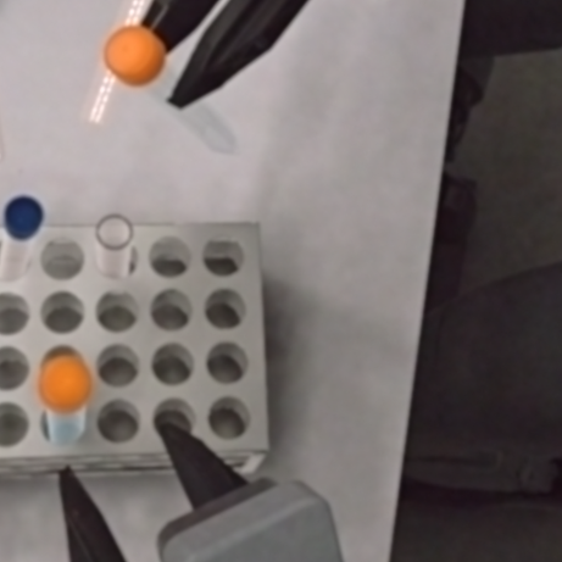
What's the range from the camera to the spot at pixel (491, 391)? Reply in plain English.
Along the camera's viewing axis, the spot at pixel (491, 391) is 31.4in out.
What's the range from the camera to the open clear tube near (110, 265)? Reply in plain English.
Along the camera's viewing axis, the open clear tube near (110, 265) is 25.4in out.
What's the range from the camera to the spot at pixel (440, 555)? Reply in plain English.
Along the camera's viewing axis, the spot at pixel (440, 555) is 54.7in out.
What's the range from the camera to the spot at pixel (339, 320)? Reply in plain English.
Along the camera's viewing axis, the spot at pixel (339, 320) is 29.1in out.
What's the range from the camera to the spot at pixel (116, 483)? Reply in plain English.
Along the camera's viewing axis, the spot at pixel (116, 483) is 28.0in out.
